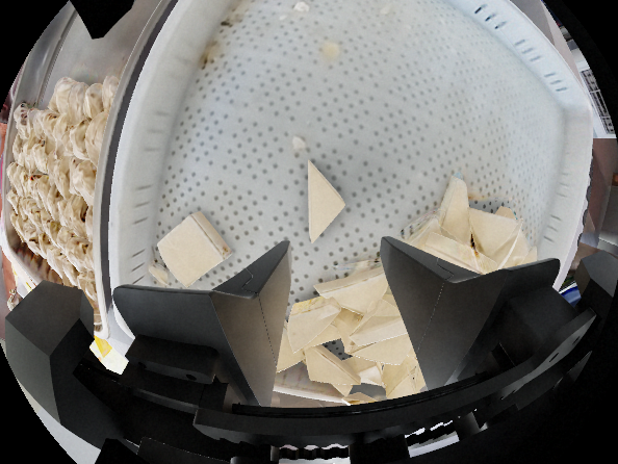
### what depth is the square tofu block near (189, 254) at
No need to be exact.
around 18 cm

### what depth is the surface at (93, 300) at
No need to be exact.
around 19 cm

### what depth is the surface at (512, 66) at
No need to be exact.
around 14 cm

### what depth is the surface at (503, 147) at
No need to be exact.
around 17 cm

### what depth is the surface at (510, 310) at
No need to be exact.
around 4 cm

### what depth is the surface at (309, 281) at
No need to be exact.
around 20 cm

